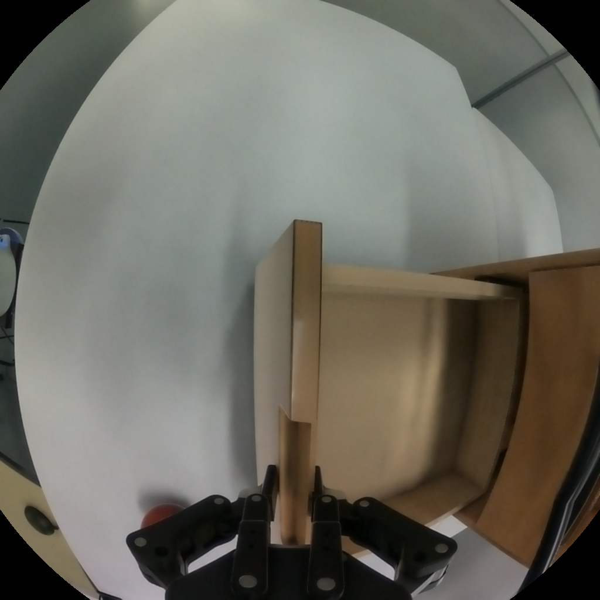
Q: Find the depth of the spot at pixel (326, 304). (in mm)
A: Approximately 224 mm.
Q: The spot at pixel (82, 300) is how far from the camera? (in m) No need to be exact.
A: Approximately 0.22 m.
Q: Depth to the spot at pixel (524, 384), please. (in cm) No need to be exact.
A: Approximately 17 cm.
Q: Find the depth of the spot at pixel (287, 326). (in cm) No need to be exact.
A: Approximately 11 cm.
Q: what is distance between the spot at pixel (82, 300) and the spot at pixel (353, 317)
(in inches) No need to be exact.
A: Approximately 12 in.
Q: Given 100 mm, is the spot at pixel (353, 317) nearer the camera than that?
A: No.
